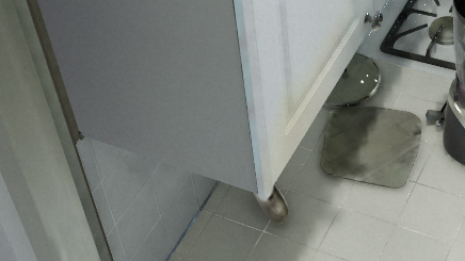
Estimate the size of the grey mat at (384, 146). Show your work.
Real size ≈ 19.0 cm
Opposite edges: (325, 136), (417, 153)
Size in the image = √((417 − 325)² + (153 − 136)²) = 94 px
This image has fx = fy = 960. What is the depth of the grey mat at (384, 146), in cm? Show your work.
Depth = focal length × real size ÷ size in the image = 960 × 19.0 ÷ 94 = 194.0 cm
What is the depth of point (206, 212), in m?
1.85
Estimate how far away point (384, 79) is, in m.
2.07
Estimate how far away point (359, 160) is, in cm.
190.1
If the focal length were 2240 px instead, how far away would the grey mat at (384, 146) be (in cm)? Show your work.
Depth = focal length × real size ÷ size in the image = 2240 × 19.0 ÷ 94 = 452.8 cm
